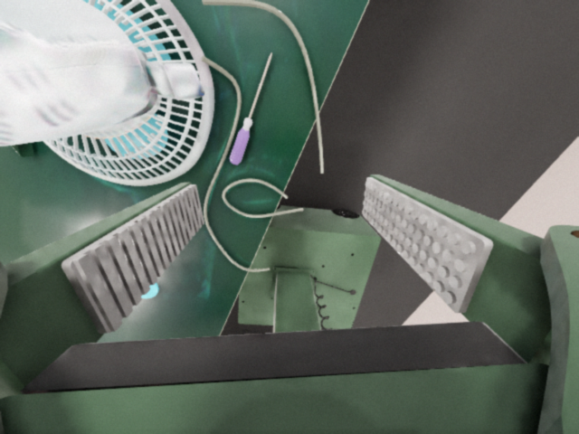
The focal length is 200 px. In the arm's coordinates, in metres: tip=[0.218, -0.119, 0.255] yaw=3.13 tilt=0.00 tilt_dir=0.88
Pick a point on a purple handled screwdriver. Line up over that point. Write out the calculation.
Purple handled screwdriver: at (237, 157)
Going straight down, the gripper lands at: (282, 155)
Gap right in the picture: about -0.060 m
Gap up in the picture: about 0.002 m
Picture right, in the arm's axes = (cos(yaw), sin(yaw)) = (cos(3.13), sin(3.13)) = (-1.000, 0.012)
Picture up, in the arm's axes = (-sin(yaw), cos(yaw)) = (-0.012, -1.000)
Move = gap right * picture right + gap up * picture up = -0.060 * (-1.000, 0.012) + 0.002 * (-0.012, -1.000) = (0.060, -0.003) m
Target = tip + move = (0.218, -0.119) + (0.060, -0.003) = (0.278, -0.122) m
Length of the move = sqrt(0.060^2 + (-0.003)^2) = 0.060 m
Already lined up (within 0.02 m)? 0.060 >= 0.02, so no
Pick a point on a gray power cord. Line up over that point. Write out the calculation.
Gray power cord: at (213, 181)
Going straight down, the gripper lands at: (282, 155)
Gap right in the picture: about -0.101 m
Gap up in the picture: about -0.031 m
Picture right, in the arm's axes = (cos(yaw), sin(yaw)) = (cos(3.13), sin(3.13)) = (-1.000, 0.012)
Picture up, in the arm's axes = (-sin(yaw), cos(yaw)) = (-0.012, -1.000)
Move = gap right * picture right + gap up * picture up = -0.101 * (-1.000, 0.012) + (-0.031) * (-0.012, -1.000) = (0.101, 0.030) m
Target = tip + move = (0.218, -0.119) + (0.101, 0.030) = (0.319, -0.089) m
Length of the move = sqrt(0.101^2 + 0.030^2) = 0.105 m
Already lined up (within 0.02 m)? 0.105 >= 0.02, so no
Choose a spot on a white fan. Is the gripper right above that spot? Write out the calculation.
White fan: at (48, 70)
Going straight down, the gripper lands at: (282, 155)
Gap right in the picture: about -0.133 m
Gap up in the picture: about 0.071 m
Picture right, in the arm's axes = (cos(yaw), sin(yaw)) = (cos(3.13), sin(3.13)) = (-1.000, 0.012)
Picture up, in the arm's axes = (-sin(yaw), cos(yaw)) = (-0.012, -1.000)
Move = gap right * picture right + gap up * picture up = -0.133 * (-1.000, 0.012) + 0.071 * (-0.012, -1.000) = (0.132, -0.073) m
Target = tip + move = (0.218, -0.119) + (0.132, -0.073) = (0.350, -0.192) m
Length of the move = sqrt(0.132^2 + (-0.073)^2) = 0.151 m
Lined up (within 0.02 m)? 0.151 >= 0.02, so no
